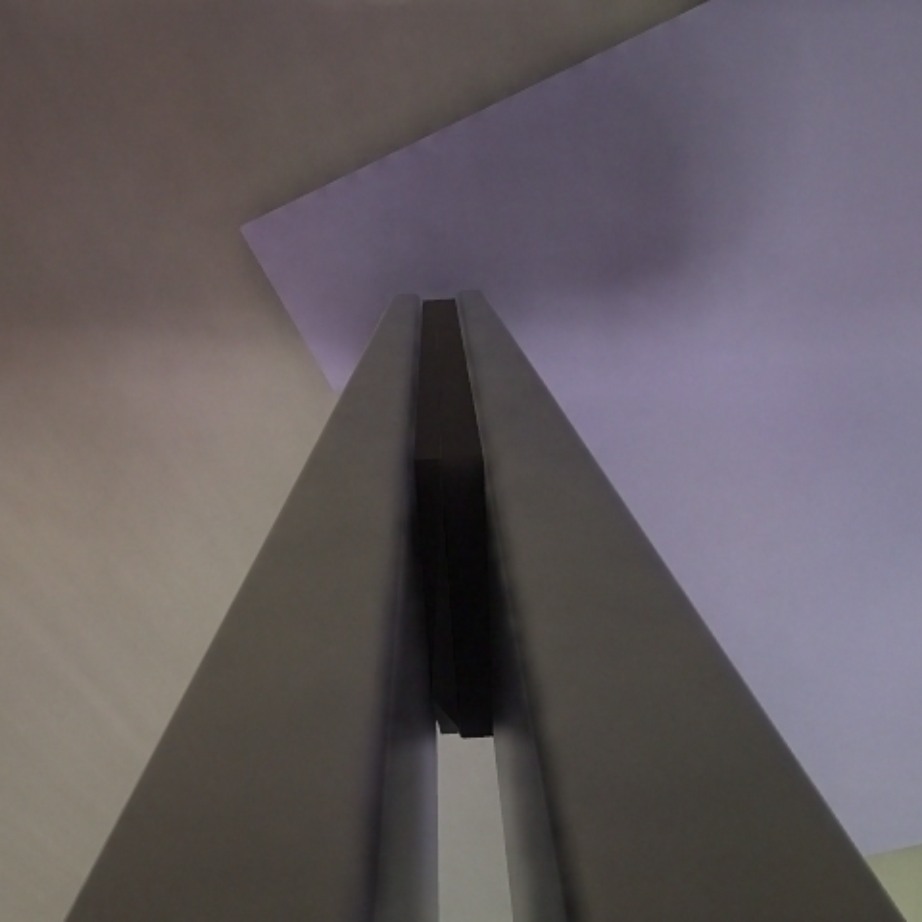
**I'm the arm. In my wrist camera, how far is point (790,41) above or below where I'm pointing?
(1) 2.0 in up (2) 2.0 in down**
(1) 2.0 in up

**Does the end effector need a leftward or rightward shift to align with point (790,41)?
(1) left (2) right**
(2) right

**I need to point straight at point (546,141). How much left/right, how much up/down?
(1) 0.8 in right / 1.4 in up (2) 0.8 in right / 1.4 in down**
(1) 0.8 in right / 1.4 in up

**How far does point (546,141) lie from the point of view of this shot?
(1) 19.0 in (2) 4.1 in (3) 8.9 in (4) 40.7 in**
(2) 4.1 in

